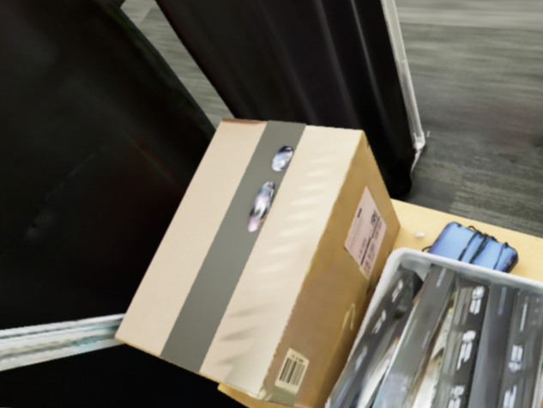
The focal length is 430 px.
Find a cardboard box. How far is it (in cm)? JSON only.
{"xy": [226, 292], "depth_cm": 58.9}
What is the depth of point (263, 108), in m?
1.138
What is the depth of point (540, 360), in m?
0.570
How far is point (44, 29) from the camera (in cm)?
64.1
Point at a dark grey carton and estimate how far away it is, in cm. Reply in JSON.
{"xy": [455, 341], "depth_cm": 61.4}
